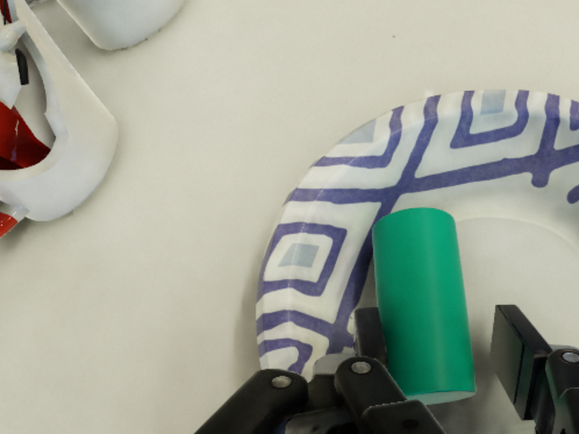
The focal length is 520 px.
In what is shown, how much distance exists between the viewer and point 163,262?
23.1 cm

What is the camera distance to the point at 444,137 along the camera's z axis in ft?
0.60

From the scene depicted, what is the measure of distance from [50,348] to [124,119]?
0.13 meters

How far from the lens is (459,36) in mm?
243

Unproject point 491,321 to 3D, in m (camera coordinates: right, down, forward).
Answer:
(0.072, 0.037, 0.174)

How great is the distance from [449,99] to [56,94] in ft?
0.57

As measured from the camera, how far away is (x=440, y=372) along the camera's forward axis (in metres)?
0.14

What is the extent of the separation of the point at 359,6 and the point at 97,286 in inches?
7.94

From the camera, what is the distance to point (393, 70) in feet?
0.80

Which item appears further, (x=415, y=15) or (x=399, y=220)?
(x=415, y=15)

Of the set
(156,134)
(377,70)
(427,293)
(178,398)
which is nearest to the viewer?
(427,293)

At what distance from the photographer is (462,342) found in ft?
0.49

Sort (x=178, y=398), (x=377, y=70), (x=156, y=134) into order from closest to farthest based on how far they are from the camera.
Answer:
(x=178, y=398)
(x=377, y=70)
(x=156, y=134)

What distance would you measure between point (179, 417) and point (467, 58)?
0.21 metres

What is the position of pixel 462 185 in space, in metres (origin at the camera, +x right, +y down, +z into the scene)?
(0.067, -0.013, 0.196)

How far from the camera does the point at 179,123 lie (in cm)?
27.0

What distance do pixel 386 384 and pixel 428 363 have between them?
4.2cm

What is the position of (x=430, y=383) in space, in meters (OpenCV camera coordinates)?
(0.041, 0.048, 0.142)

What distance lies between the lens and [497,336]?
0.504ft

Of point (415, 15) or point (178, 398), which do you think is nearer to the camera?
point (178, 398)

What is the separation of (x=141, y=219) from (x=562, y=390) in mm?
202

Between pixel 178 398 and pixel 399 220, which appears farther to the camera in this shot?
pixel 178 398

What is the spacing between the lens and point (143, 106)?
11.30 inches
